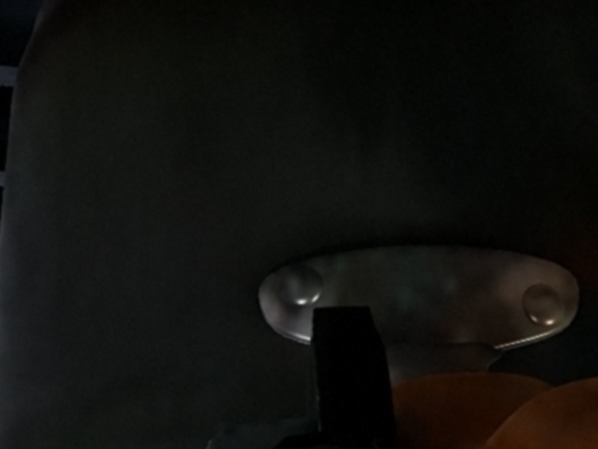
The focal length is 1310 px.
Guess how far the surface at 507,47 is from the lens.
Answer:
The camera is 246mm from the surface at 507,47.
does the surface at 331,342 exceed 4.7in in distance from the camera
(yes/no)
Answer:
Yes.
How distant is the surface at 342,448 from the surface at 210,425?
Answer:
Just about 98mm.
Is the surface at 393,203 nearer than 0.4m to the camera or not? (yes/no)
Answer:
Yes.
